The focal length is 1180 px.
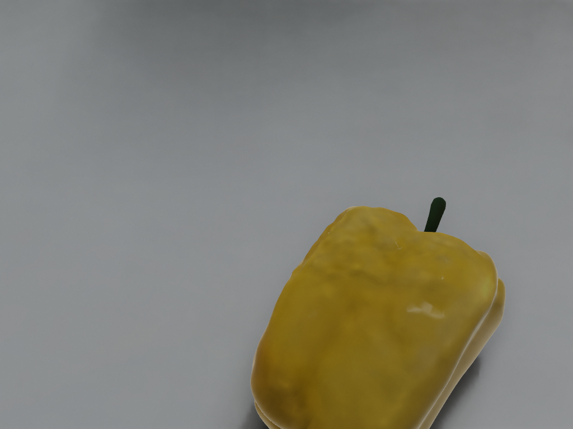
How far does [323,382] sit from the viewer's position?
1.192 ft

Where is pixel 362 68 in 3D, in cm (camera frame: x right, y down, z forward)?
(3.4, -6.6, 52.8)

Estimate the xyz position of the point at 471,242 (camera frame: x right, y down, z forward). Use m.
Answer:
(0.073, 0.011, 0.466)

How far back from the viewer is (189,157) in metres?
0.500

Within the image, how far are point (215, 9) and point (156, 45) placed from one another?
0.114 ft

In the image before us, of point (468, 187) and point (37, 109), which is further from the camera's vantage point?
point (37, 109)

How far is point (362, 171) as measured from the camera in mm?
491

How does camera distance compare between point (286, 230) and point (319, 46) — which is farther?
point (319, 46)

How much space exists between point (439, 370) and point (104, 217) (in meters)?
0.175

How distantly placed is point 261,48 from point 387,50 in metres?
0.058

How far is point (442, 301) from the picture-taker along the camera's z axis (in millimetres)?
368

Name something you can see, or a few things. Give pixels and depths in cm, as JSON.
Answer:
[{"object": "yellow pepper", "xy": [346, 309], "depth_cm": 37.1}]

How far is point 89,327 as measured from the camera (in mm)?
448

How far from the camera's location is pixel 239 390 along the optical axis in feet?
1.407

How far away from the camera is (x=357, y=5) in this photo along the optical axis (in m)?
0.554

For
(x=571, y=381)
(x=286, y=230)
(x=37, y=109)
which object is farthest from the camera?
(x=37, y=109)

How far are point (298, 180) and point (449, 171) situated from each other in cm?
6.3

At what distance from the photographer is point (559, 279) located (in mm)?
453
